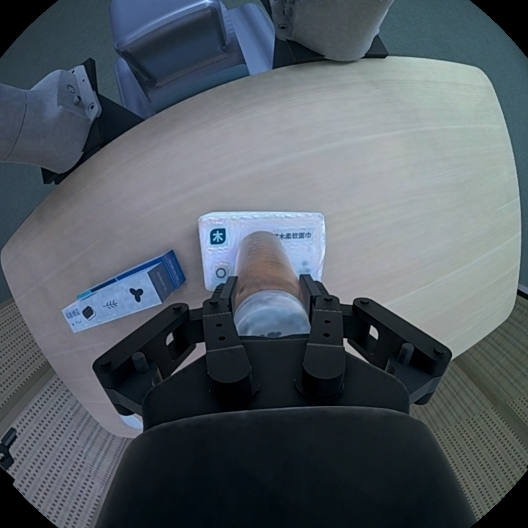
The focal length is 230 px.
1. What advance is still needed to bring the fingertips level with the white cookie box at (x=147, y=291) (centimetres)? Number only.
10.0
2. What advance is still needed to bring the fingertips level with the blue cookie box at (x=166, y=257) (centimetres)? Number only.
16.0
3. I need to point straight at the white cookie box at (x=147, y=291). How much left/right, how much up/down (centimetres)?
left 15.0 / down 4.8
4. Which way should the end effector shift to line up with the blue cookie box at (x=166, y=257), left or right?
left
